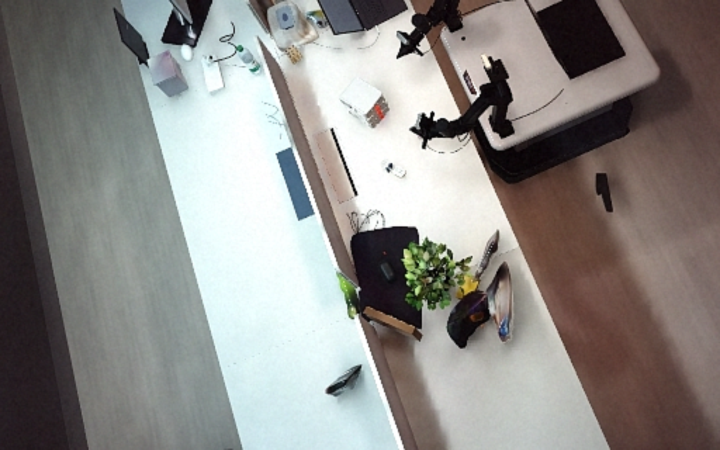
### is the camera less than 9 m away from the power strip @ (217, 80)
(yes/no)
Yes.

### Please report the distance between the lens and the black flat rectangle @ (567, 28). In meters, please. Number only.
3.71

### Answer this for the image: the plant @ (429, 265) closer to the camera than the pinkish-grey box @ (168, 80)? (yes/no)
Yes.

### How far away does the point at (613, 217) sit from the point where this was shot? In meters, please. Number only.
4.16

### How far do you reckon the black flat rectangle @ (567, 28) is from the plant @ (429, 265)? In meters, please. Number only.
1.28

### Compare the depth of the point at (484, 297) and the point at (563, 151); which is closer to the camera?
point at (484, 297)

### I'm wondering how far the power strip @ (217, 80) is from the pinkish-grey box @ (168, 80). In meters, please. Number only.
0.24

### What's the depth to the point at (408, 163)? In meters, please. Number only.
3.73

